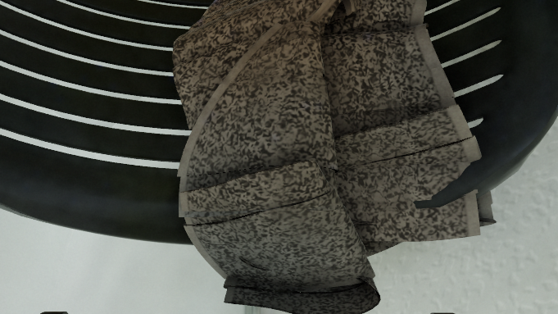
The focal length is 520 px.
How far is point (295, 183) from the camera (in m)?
0.292
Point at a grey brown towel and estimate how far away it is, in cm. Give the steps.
Position in the image: (328, 65)
Edge pixels: (185, 146), (452, 89)
Size in the image = √((452 - 185)² + (146 - 89)²) = 273 px
Real size ≈ 16.9 cm
Distance = focal length · real size / size in the image = 520 · 16.9 / 273 = 32.2 cm
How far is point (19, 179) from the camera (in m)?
0.345
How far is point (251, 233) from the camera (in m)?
0.318
